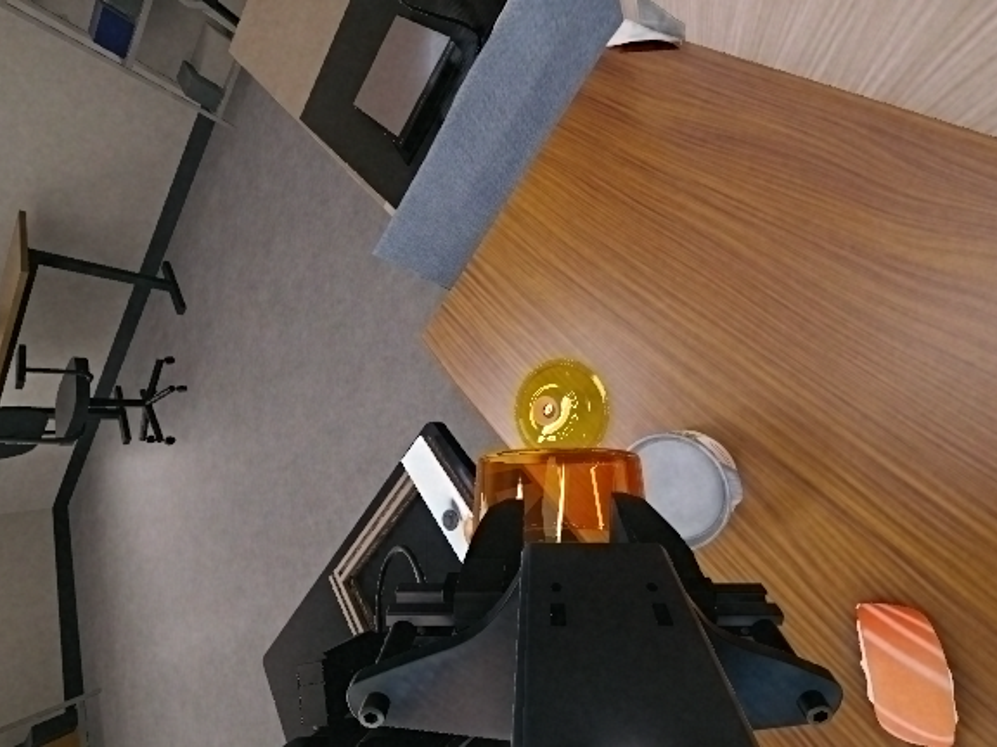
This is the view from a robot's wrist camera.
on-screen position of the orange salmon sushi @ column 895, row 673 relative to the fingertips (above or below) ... Below.
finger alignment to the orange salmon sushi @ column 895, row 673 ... Right 16.3 cm, down 9.7 cm.
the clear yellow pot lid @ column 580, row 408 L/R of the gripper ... Right.
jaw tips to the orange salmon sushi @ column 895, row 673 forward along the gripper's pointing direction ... 2.1 cm.
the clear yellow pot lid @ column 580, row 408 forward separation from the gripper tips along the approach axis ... 15.6 cm.
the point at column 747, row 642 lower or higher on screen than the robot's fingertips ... Lower.
